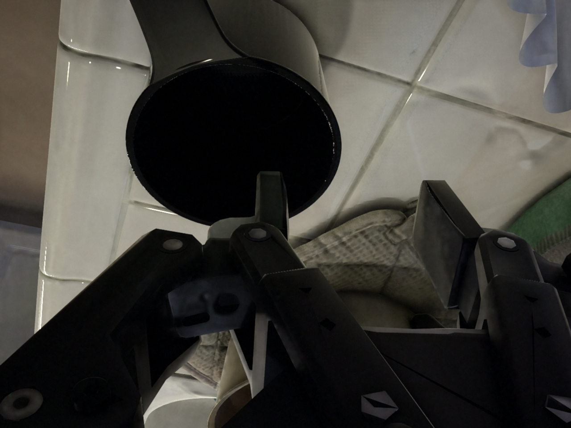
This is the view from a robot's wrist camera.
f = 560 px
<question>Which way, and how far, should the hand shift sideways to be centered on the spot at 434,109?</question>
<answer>right: 6 centimeters</answer>
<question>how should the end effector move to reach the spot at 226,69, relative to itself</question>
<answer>left: 4 centimeters, up: 2 centimeters, forward: 9 centimeters</answer>
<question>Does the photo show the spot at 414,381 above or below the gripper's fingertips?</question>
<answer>below</answer>
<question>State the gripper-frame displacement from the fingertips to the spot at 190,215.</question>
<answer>left: 5 centimeters, down: 3 centimeters, forward: 5 centimeters</answer>
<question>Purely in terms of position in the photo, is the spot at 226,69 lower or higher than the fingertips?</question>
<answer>higher</answer>
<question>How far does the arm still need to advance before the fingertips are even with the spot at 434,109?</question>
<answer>10 centimeters</answer>
